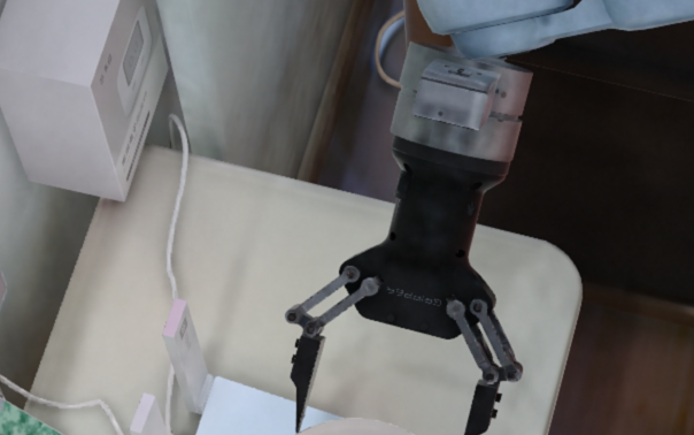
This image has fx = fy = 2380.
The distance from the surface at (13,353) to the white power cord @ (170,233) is 0.19 metres.
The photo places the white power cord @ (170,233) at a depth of 1.66 metres.
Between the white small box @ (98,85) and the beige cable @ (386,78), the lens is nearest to the white small box.
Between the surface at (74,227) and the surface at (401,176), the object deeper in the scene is the surface at (74,227).
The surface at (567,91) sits 2.13 metres from the camera.
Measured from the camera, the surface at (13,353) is 1.78 metres away.
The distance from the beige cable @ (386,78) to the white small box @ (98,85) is 0.69 metres.
